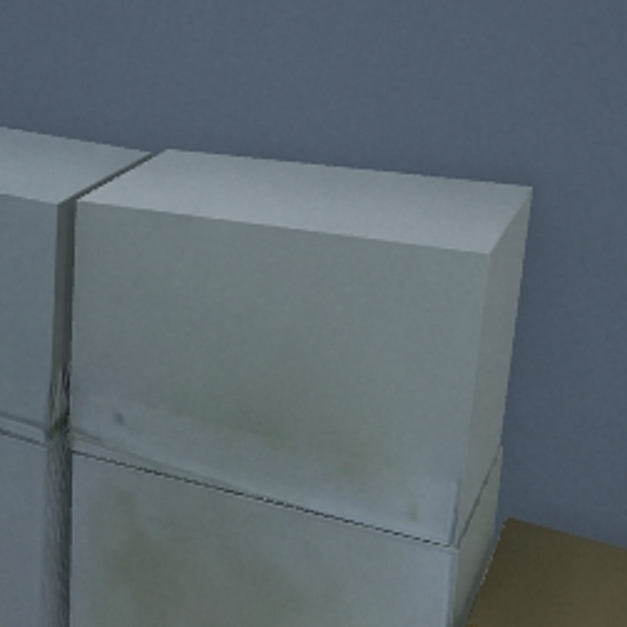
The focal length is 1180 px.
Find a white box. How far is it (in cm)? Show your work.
Pixel: (329, 354)
Edge pixels: (72, 314), (509, 368)
Size in pixels = sqrt((509 - 72)^2 + (368 - 314)^2) = 440 px
Actual size: about 29.4 cm
Depth = focal length * actual size / size in pixels = 1180 * 29.4 / 440 = 78.8 cm
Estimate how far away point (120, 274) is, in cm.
79.2
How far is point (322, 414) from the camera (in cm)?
74.9
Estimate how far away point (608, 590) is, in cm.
78.2
